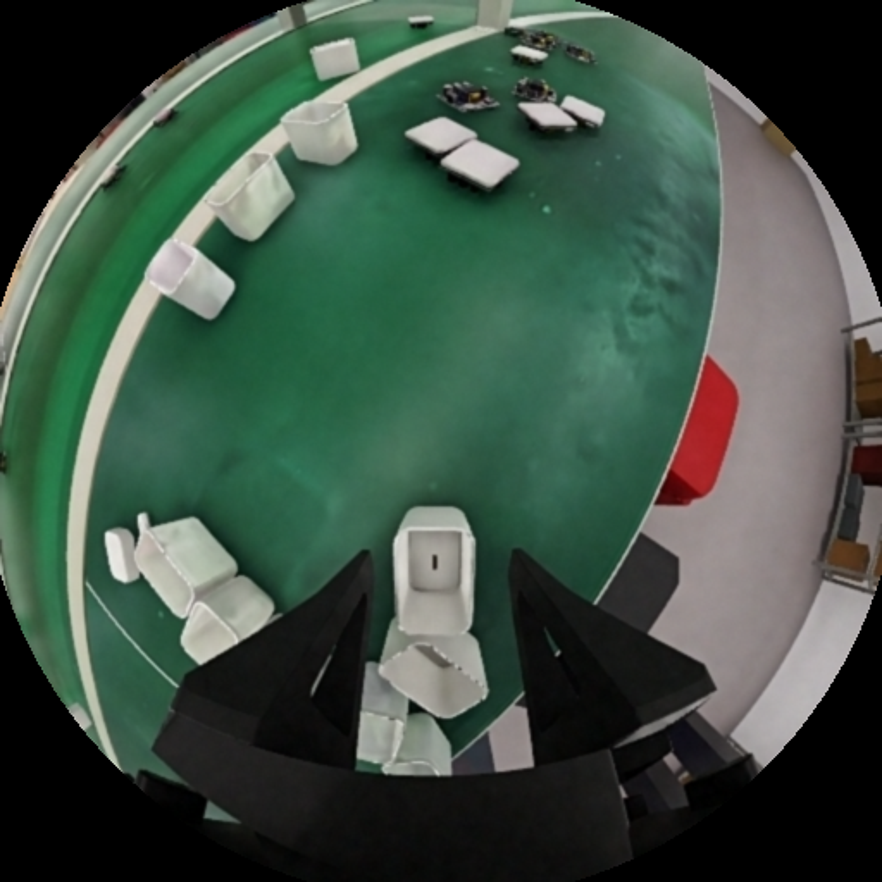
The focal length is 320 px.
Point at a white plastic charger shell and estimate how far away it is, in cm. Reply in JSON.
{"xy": [448, 571], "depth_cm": 14.7}
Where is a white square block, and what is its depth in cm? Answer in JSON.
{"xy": [486, 159], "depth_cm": 13.6}
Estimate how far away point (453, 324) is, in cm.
15.3
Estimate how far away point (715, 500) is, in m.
0.939
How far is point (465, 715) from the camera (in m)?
0.146
